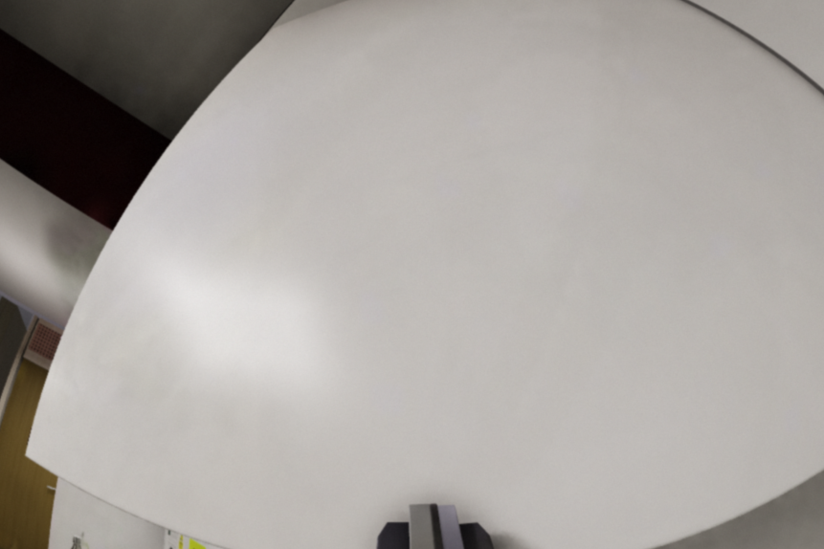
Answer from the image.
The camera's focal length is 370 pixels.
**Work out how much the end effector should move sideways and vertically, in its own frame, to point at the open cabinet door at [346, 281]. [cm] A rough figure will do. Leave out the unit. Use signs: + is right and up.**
-3, 5

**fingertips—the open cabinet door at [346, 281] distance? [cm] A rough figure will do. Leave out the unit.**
9

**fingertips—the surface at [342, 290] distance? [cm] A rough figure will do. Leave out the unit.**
9

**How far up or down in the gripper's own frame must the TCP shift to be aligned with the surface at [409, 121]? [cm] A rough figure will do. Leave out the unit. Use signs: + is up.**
13

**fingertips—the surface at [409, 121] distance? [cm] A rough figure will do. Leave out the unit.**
19

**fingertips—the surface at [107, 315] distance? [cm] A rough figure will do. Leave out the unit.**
22

